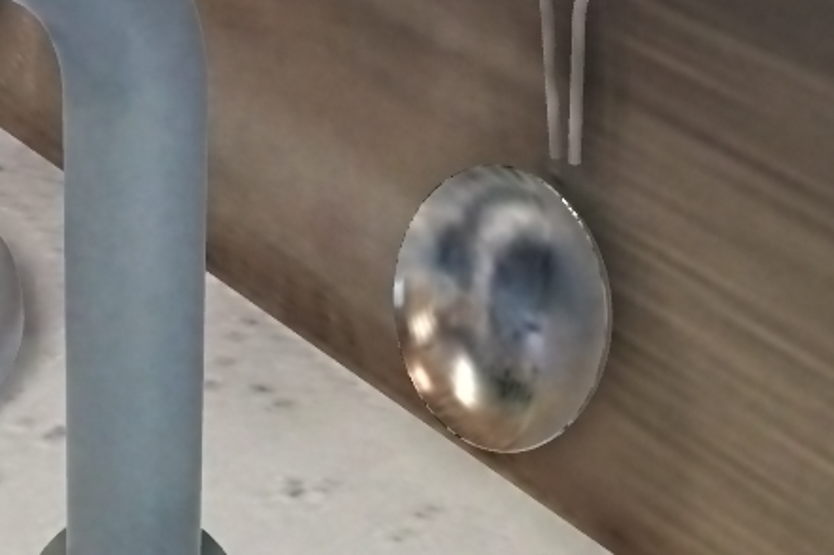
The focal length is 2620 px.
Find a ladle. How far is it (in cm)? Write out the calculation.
Position in the image: (502, 369)
Opposite edges: (501, 164), (501, 452)
Size in the image = 452 - 164 = 288 px
Real size ≈ 5.2 cm
Distance from the camera = focal length * real size / size in the image = 2620 * 5.2 / 288 = 47.3 cm
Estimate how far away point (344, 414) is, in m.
0.541
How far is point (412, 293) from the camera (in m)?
0.500
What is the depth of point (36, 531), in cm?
50.6
